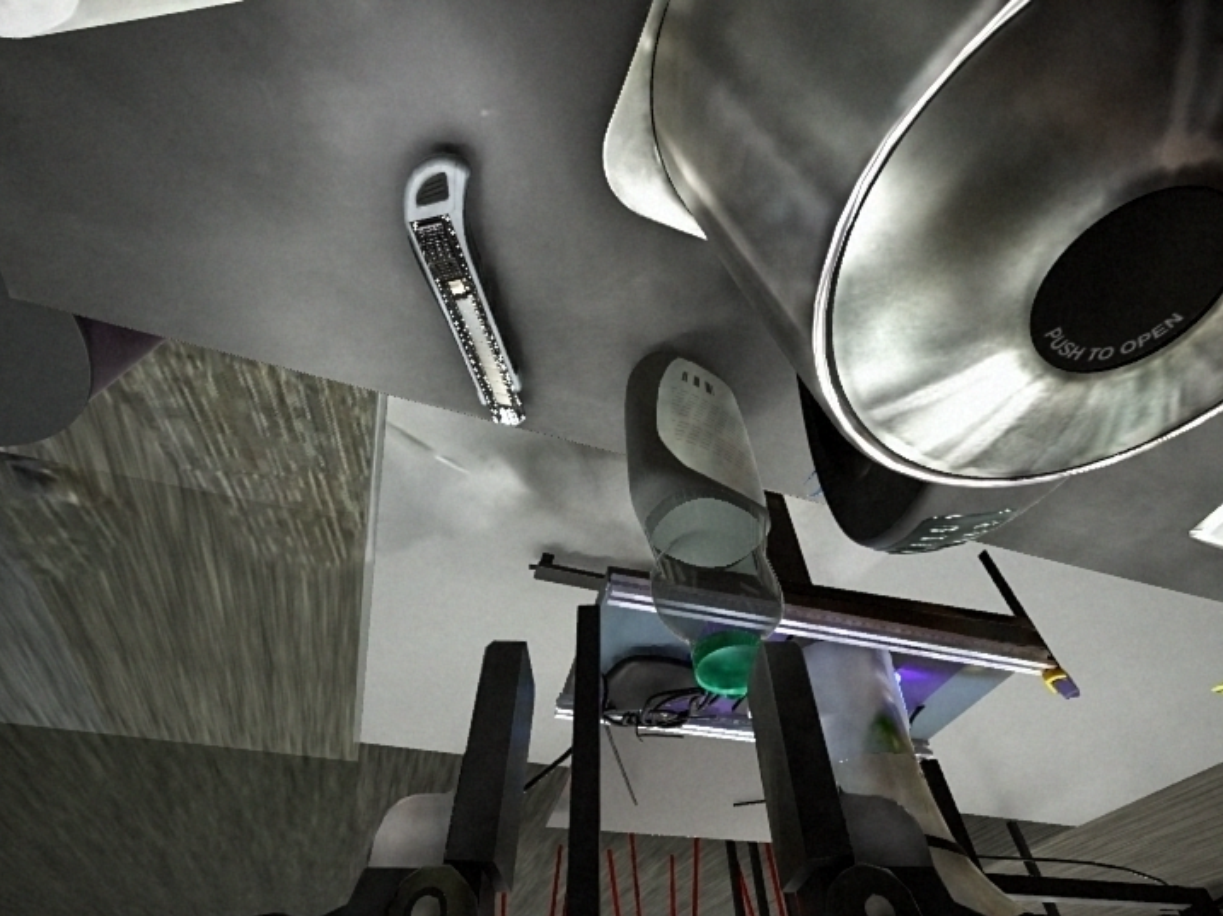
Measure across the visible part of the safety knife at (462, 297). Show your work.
Real size ≈ 15.3 cm
Endpoints: (428, 155), (491, 414)
Size in the image = √((491 − 428)² + (414 − 155)²) = 267 px
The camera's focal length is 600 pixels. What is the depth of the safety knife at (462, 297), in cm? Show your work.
Distance = focal length × real size ÷ size in the image = 600 × 15.3 ÷ 267 = 34.4 cm
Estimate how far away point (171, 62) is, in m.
0.28
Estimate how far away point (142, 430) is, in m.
1.47
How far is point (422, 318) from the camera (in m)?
0.37
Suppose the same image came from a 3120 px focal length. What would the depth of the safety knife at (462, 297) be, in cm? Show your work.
Distance = focal length × real size ÷ size in the image = 3120 × 15.3 ÷ 267 = 178.8 cm
